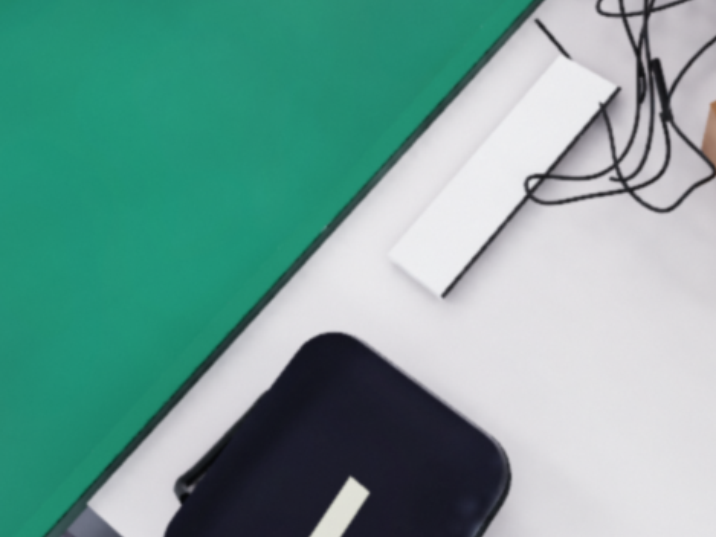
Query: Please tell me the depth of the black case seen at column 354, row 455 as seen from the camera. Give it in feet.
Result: 5.5 feet
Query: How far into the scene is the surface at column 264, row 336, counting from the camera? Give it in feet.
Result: 5.9 feet
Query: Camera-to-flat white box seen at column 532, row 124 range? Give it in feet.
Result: 6.1 feet
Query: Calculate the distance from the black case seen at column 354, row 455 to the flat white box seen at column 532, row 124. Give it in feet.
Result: 1.3 feet
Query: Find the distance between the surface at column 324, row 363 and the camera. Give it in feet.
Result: 5.6 feet
